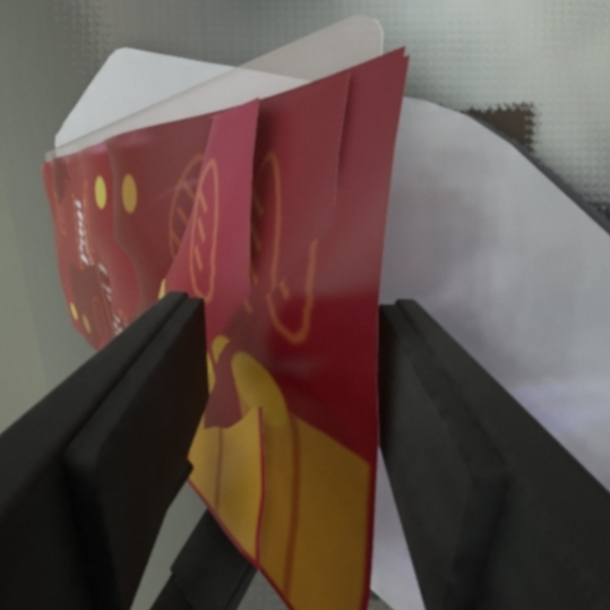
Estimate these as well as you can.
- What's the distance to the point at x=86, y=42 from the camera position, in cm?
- Approximately 17.0 cm.
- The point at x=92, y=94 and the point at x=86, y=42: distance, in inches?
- 1.0 in or so.
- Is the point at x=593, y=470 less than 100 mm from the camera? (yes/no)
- Yes.
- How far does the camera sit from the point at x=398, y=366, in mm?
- It's 56 mm away.
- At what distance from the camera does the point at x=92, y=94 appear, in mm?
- Maybe 171 mm.
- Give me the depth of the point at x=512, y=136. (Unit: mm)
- The depth is 66 mm.
